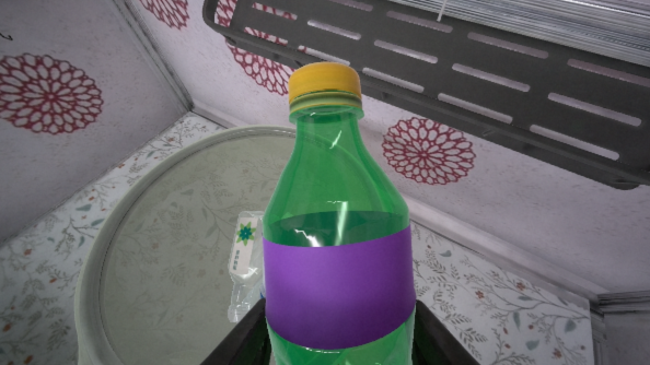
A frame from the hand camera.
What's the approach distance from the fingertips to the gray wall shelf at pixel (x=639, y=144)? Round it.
12 centimeters
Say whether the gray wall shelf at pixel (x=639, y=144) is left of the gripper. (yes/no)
no
